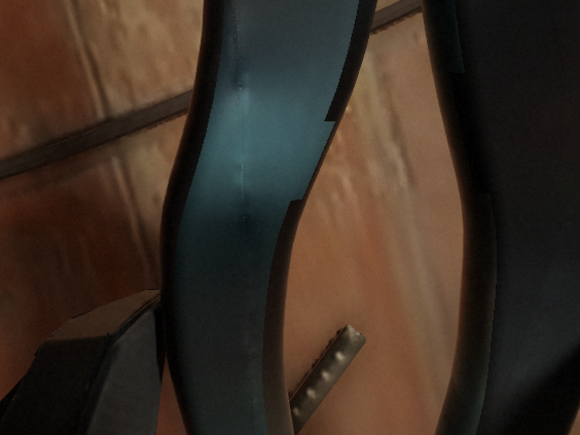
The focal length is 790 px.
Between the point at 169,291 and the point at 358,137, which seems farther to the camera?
the point at 358,137

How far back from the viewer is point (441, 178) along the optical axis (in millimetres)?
184

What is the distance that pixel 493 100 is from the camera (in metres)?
0.081

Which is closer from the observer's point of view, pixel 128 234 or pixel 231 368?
pixel 231 368

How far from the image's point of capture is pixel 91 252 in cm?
17.4

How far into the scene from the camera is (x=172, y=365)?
98mm

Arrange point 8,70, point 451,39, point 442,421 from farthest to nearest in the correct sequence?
point 8,70 > point 442,421 > point 451,39

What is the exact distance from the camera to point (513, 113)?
8.2 cm

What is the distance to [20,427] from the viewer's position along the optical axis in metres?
0.068

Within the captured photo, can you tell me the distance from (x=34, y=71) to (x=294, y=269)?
7.1cm

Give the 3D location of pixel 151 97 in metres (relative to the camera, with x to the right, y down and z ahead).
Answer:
(-0.030, -0.026, 0.175)

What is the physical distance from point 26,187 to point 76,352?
0.103 metres

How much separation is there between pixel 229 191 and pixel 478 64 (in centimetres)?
2.9

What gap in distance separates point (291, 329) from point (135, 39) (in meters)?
0.073

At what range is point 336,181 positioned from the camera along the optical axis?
181mm

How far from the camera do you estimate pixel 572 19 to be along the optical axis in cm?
7.8

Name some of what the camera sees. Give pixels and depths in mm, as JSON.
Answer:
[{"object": "thin grey metal strip", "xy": [325, 381], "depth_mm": 176}]

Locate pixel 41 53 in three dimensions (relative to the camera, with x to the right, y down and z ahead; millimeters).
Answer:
(-53, -35, 172)
